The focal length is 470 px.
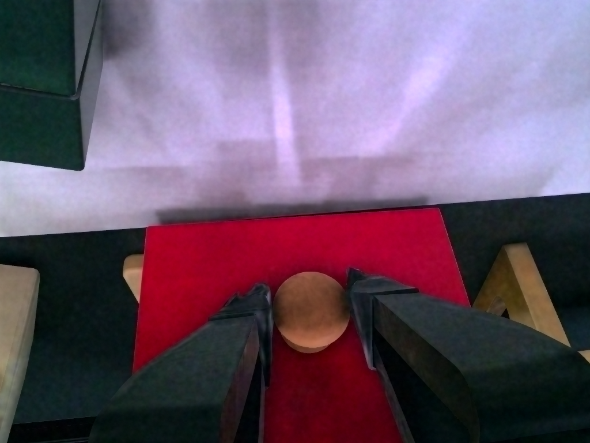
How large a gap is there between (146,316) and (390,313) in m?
0.09

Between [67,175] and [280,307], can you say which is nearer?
[280,307]

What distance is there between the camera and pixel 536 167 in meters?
0.18

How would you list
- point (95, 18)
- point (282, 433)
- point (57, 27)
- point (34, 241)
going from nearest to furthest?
point (57, 27)
point (95, 18)
point (282, 433)
point (34, 241)

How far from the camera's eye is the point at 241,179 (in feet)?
0.56

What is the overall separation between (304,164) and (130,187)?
6.3 centimetres

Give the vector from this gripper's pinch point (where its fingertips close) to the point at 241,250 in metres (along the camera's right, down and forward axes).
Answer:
(-0.023, -0.009, 0.024)

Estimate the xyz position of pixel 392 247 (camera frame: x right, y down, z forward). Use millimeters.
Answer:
(36, 10, 176)

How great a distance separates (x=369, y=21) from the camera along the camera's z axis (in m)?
0.12

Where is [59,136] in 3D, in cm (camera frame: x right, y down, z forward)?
(-4.8, -1.7, 9.5)

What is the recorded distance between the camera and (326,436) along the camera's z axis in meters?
0.14

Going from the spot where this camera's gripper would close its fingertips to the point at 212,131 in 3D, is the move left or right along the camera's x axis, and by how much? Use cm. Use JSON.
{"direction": "left", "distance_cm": 2.9}

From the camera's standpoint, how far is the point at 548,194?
197mm

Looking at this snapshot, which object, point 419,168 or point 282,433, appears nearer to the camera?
point 282,433

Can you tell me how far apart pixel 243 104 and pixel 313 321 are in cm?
6.8

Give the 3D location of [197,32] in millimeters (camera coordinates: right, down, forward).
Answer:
(-25, -48, 120)

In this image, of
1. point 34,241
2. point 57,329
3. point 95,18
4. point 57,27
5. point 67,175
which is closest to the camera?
point 57,27

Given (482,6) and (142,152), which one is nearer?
(482,6)

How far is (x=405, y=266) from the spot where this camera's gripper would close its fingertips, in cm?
4.4

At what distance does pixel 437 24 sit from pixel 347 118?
38mm

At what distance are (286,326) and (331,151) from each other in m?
0.06

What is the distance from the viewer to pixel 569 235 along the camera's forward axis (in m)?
0.24

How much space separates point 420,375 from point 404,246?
8.7 cm

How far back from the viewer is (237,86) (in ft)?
0.45

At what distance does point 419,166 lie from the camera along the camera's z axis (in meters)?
0.17

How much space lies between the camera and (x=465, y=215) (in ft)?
0.72

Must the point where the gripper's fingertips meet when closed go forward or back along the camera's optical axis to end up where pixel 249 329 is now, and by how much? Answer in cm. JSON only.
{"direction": "back", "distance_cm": 4.1}
